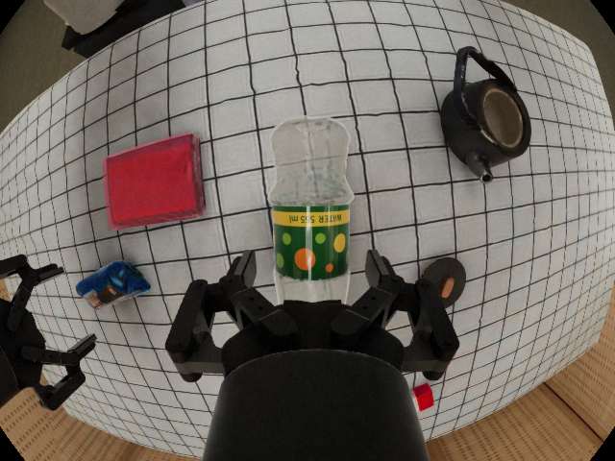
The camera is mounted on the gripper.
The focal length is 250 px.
The lateral move that lines the hand up with the red flat case @ (177, 182) is 5 inches to the left.
To center on the black kettle @ (495, 118), the arm must translate right.
The separation between the fingertips and the blue snack packet @ (127, 285) measures 8 inches.
Looking through the camera, the black kettle @ (495, 118) is about 8 inches away.
Your fingertips get to the surface at (421, 33) if you move the hand 5 inches to the right, 9 inches up and 4 inches forward.
